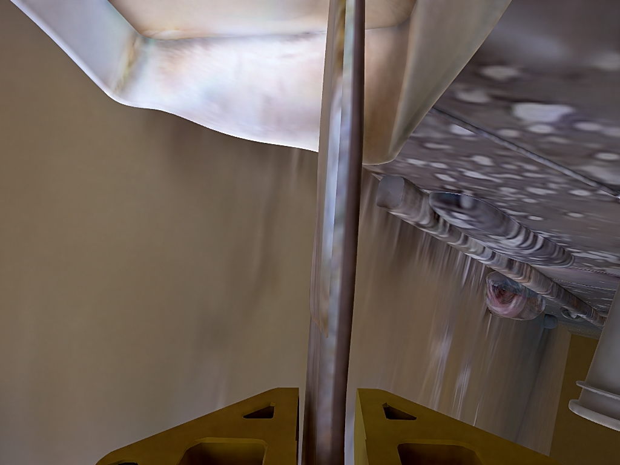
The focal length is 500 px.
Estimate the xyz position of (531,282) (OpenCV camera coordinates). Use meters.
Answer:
(0.377, 0.085, 0.860)

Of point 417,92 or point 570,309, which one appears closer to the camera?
point 417,92

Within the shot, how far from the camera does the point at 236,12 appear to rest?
185 mm

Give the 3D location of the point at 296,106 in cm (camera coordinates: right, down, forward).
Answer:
(-0.6, -5.1, 20.7)

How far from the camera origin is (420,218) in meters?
0.53

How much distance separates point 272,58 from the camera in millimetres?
206

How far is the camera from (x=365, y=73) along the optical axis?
20.4 centimetres

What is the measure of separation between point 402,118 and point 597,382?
499 millimetres

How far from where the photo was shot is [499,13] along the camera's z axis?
0.09 m

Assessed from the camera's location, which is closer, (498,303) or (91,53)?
(91,53)

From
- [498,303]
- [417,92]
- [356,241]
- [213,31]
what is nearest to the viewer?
[356,241]

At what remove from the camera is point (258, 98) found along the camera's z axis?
20.6 cm

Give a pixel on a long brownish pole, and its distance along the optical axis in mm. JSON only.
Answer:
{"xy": [390, 187], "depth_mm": 500}

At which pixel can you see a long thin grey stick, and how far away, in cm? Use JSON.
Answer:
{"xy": [530, 154], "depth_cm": 34.8}

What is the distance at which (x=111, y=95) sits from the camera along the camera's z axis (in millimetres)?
193

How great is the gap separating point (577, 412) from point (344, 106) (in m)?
0.59

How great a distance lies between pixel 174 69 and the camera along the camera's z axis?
0.676 feet

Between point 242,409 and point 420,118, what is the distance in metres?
0.10
